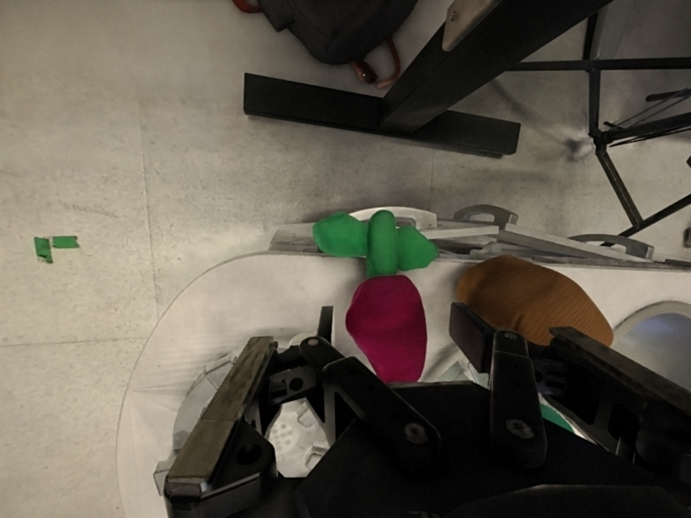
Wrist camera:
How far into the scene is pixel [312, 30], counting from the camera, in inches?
20.1 inches
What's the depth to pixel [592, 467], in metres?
0.065 metres
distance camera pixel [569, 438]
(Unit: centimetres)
7.3 centimetres
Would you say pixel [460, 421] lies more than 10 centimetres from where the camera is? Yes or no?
No
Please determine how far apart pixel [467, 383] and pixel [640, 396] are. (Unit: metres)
0.047 metres
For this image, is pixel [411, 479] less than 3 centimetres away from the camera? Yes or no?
No
